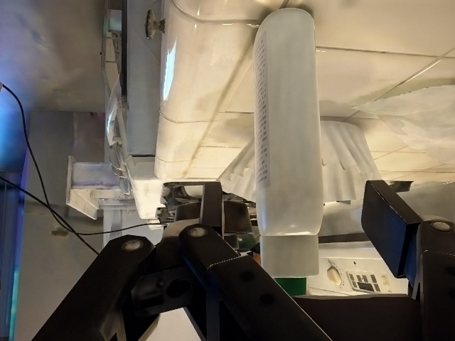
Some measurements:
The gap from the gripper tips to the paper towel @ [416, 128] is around 8.7 inches.
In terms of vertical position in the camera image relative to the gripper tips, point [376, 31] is further up.
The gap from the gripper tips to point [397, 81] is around 5.8 inches.
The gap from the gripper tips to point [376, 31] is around 3.9 inches.
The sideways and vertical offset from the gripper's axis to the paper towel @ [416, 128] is 5.4 inches to the right and 0.9 inches down.
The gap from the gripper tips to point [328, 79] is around 4.8 inches.
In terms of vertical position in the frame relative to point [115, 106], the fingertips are further down.
